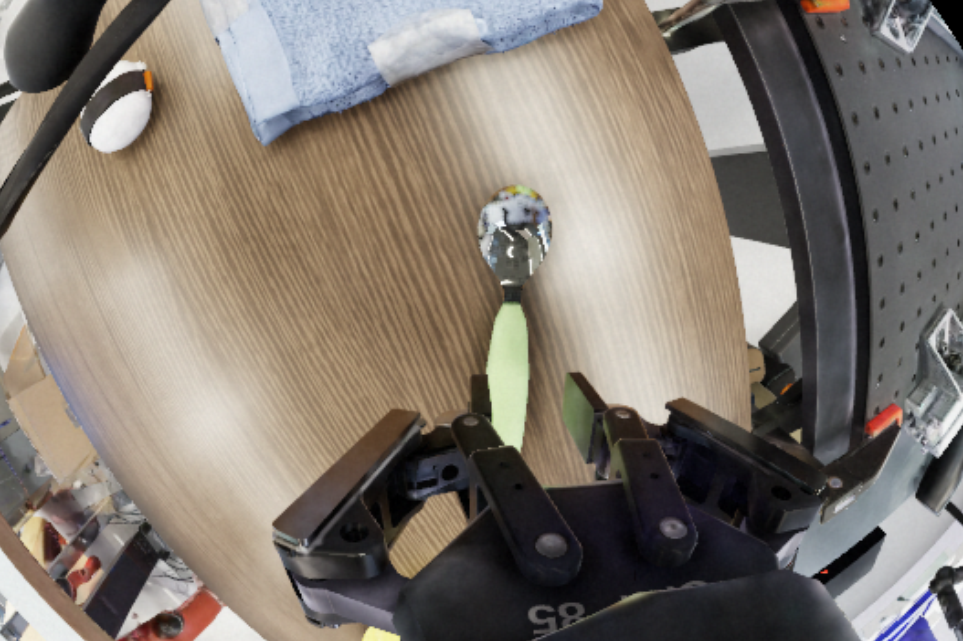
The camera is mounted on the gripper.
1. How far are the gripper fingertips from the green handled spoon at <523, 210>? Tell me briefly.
8 cm away.
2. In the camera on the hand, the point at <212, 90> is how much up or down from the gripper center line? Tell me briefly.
15 cm up.
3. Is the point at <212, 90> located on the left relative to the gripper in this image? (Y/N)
Y
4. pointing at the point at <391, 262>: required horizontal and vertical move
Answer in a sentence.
Jog 6 cm to the left and 5 cm up.
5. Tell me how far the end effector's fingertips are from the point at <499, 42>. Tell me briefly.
Close to 15 cm.
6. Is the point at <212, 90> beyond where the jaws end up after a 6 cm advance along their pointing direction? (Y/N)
N
